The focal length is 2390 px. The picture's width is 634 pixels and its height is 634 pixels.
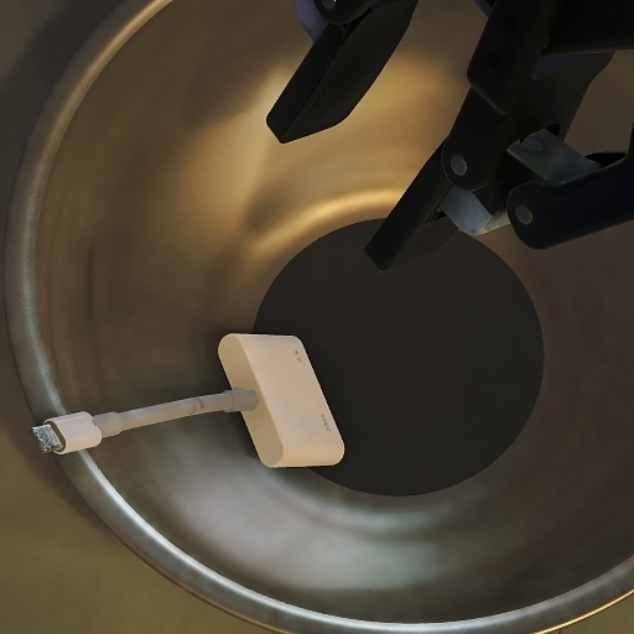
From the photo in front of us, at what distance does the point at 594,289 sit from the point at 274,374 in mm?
92

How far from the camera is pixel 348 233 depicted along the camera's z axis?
0.66 meters

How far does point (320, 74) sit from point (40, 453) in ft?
0.56

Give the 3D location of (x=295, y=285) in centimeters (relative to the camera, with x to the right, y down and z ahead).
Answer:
(-0.6, -0.9, 65.6)

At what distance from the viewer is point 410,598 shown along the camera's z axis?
60.2 cm

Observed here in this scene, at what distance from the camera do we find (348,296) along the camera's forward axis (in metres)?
0.66

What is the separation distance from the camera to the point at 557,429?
0.64 meters

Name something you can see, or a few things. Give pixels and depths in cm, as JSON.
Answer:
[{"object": "white video adapter", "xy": [274, 404], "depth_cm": 61.9}]

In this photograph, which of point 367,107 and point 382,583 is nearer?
point 382,583

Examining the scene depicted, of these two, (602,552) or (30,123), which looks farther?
(30,123)

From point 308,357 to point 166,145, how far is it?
69 millimetres

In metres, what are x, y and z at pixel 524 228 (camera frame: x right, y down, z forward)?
(0.042, -0.018, 0.482)

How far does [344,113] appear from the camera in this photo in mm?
544

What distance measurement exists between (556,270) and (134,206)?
11.7 centimetres

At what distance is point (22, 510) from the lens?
2.087 ft

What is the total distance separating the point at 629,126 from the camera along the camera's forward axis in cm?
63.5

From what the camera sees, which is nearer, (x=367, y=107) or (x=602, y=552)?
(x=602, y=552)

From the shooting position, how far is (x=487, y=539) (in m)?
0.62
